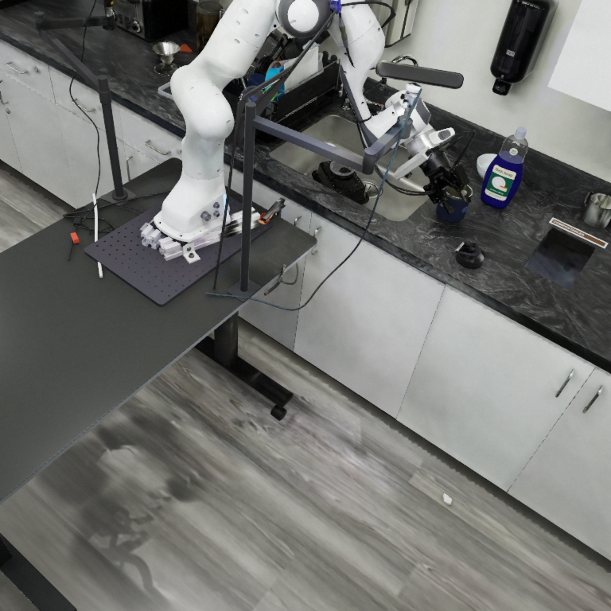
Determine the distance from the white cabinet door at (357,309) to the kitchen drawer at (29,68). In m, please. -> About 1.66 metres.
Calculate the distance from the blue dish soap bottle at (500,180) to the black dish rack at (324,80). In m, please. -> About 0.73 metres.
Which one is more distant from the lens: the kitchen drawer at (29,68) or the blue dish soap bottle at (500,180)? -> The kitchen drawer.
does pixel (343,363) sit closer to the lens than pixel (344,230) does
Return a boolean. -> False
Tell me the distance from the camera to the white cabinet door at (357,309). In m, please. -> About 2.11 metres.
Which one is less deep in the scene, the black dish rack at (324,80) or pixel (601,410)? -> Pixel (601,410).
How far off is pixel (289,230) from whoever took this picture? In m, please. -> About 1.87 metres.
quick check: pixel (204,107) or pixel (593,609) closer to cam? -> Pixel (204,107).
